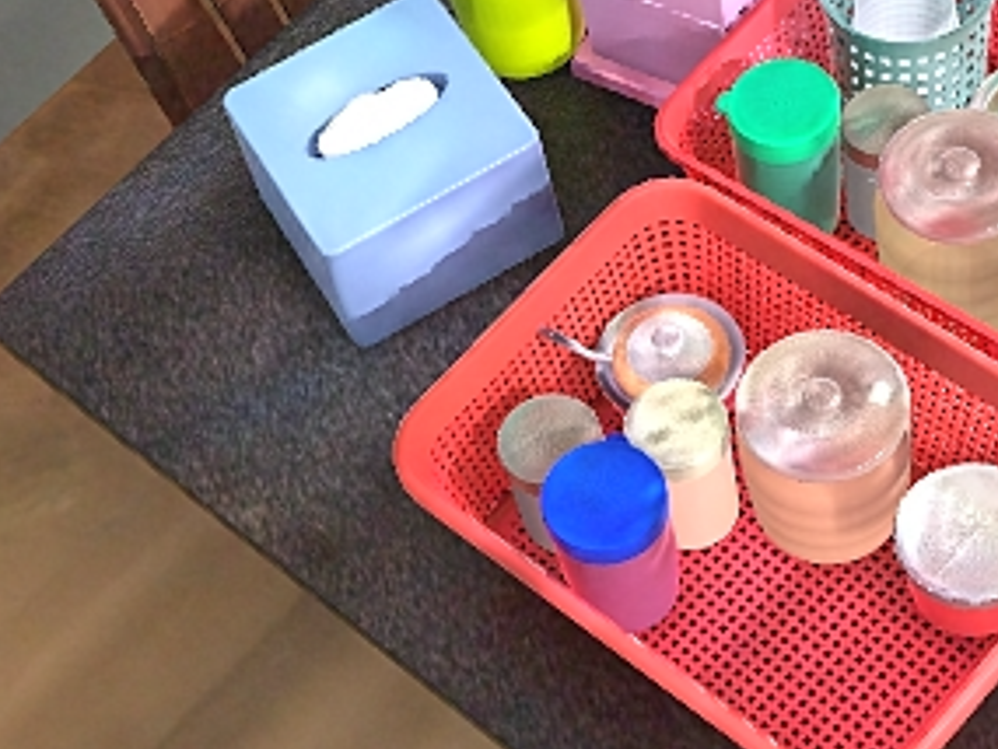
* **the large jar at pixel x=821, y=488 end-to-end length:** 0.117 metres
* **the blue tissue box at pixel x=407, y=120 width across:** 0.151 metres
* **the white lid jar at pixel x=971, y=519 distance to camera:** 1.034 metres
